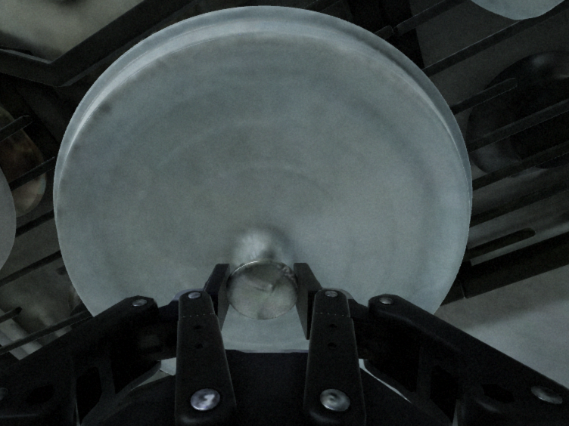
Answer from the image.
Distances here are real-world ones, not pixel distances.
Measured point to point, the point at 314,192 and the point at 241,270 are 57mm apart.
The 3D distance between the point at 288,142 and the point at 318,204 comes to 38mm.
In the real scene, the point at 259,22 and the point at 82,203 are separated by 121mm, point to point.
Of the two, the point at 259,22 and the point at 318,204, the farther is the point at 318,204.
